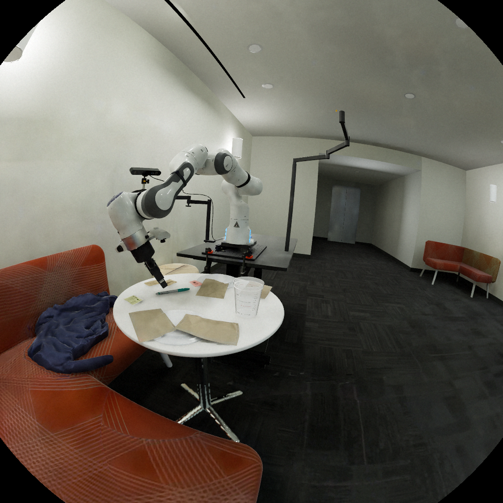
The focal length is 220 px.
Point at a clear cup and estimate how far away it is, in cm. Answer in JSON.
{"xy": [248, 303], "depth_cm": 62.3}
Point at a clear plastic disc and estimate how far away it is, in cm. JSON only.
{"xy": [216, 277], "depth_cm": 95.5}
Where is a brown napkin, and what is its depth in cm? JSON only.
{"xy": [225, 331], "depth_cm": 55.1}
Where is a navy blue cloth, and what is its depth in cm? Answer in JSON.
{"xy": [59, 349], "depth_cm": 55.7}
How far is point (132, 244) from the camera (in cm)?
60.6
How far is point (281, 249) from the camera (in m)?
1.530
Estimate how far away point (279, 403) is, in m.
1.015
